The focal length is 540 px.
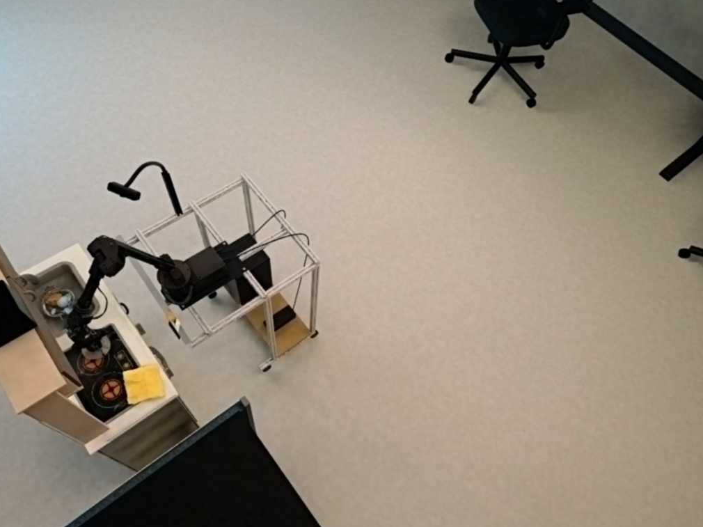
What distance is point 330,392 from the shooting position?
2.351 metres

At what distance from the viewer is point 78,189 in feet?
8.997

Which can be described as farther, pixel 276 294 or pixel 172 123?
pixel 172 123

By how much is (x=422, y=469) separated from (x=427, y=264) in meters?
0.974

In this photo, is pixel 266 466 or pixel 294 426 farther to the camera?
pixel 294 426

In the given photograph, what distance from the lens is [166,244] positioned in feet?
8.641

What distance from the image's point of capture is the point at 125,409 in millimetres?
1587

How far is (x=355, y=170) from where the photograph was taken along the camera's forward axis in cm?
294.8

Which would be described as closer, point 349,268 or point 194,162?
point 349,268

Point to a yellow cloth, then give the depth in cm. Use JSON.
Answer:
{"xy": [141, 384], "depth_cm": 161.5}

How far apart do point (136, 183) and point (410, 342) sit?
1620 millimetres

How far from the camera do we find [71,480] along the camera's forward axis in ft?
6.892

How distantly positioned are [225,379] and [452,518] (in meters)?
1.098

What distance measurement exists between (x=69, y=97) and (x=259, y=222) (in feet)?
4.469

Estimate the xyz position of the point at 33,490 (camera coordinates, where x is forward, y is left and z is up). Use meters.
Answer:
(2.073, 1.227, -0.874)

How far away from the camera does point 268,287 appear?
8.037 ft

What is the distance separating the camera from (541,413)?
2.385m

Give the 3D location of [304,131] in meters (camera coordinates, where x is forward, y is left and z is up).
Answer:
(3.053, 0.267, 0.751)
